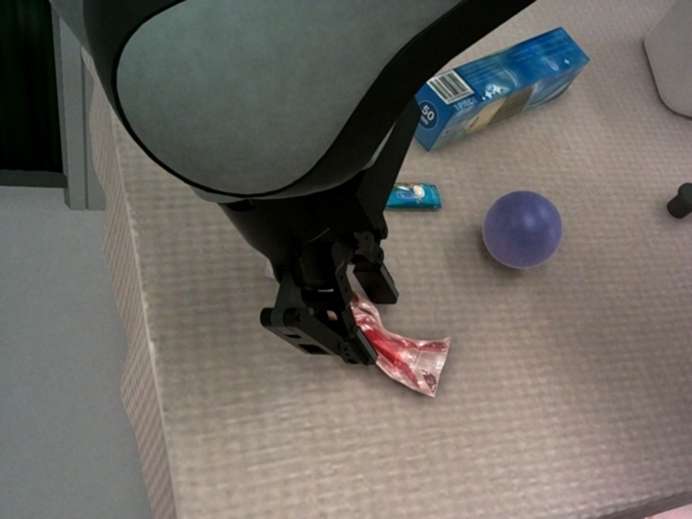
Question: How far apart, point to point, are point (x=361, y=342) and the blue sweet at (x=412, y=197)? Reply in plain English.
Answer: Measured in 3D, the distance from point (x=361, y=342) to the blue sweet at (x=412, y=197) is 16.8 cm.

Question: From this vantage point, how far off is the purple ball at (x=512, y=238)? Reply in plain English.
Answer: From the lens, the purple ball at (x=512, y=238) is about 53.7 cm away.

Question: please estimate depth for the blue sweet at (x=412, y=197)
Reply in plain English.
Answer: Seen from the camera, the blue sweet at (x=412, y=197) lies at a depth of 57.6 cm.

